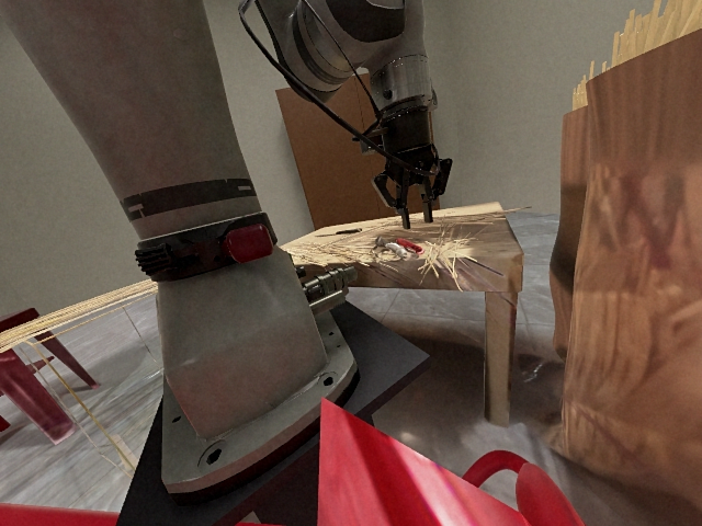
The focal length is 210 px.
- The dark red plastic stool located at (18, 391) and point (398, 8): which of them is farther from the lens? Answer in a sentence.
- Of the pair the dark red plastic stool located at (18, 391) and point (398, 8), the one farther out is the dark red plastic stool located at (18, 391).
- Between point (309, 460) and point (412, 179), what's closest to the camera? Answer in a sentence.
- Between point (309, 460) and point (412, 179), the one closer to the camera is point (309, 460).
- Roughly how far is the dark red plastic stool located at (18, 391) from point (412, 179) in the actual scene in inches? Answer in a sentence.
- In the real scene, the dark red plastic stool located at (18, 391) and point (412, 179) are separated by 52.5in, point to point.
- Give me the depth of point (657, 236). Measure in inches. Answer in a sentence.
- Measured from the camera, point (657, 236) is 8.9in away.
- Okay, point (611, 90) versus point (596, 476): which one's closer to the camera? Answer in a sentence.
- Weighing point (611, 90) against point (596, 476) for camera distance, the nearer is point (611, 90).
- Tell me how far into the scene point (595, 475) sits, measured from the camera. Measure in inches. Answer in a sentence.
- Point (595, 475) is at a depth of 13.9in.
